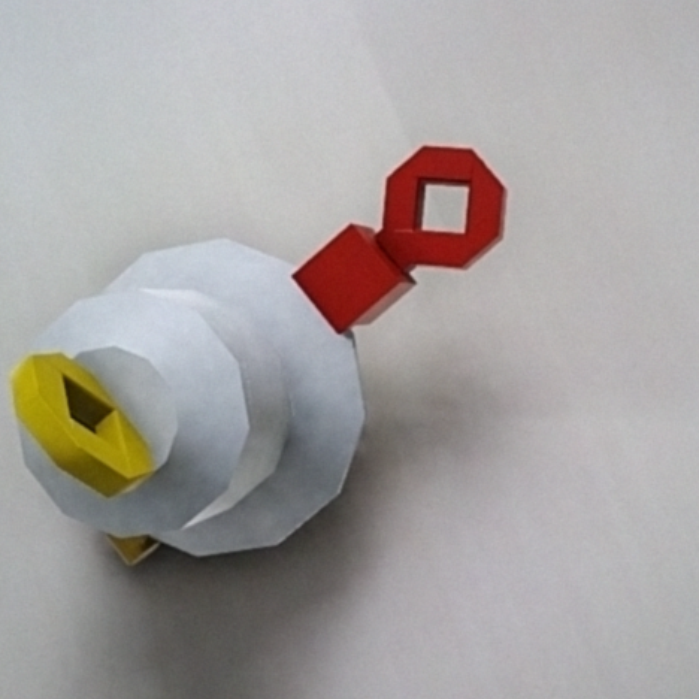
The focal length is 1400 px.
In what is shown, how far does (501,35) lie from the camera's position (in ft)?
1.31

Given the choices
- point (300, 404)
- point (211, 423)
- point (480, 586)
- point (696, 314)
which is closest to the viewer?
point (211, 423)

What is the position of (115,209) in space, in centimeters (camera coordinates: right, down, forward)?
(-6.1, -3.7, 37.4)

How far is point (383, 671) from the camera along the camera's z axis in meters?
0.35

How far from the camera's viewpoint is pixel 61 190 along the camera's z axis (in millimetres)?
374

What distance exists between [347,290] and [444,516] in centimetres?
7.3

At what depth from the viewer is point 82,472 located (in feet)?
0.84

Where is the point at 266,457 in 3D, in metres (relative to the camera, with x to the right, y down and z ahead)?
(-0.018, 0.024, 0.306)

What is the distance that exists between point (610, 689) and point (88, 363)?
0.536ft

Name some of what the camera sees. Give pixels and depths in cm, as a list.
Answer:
- bell (265,365): 30.1 cm
- red octagonal ring (465,253): 32.8 cm

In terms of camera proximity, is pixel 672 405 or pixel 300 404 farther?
pixel 672 405

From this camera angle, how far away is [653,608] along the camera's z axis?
0.36 m

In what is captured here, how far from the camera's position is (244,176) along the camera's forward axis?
1.247 feet

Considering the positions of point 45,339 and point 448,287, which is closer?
point 45,339

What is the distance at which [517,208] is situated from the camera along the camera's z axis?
0.39m

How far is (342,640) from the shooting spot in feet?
1.16

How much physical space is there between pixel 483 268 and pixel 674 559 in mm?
93

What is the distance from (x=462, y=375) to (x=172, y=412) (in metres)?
0.12
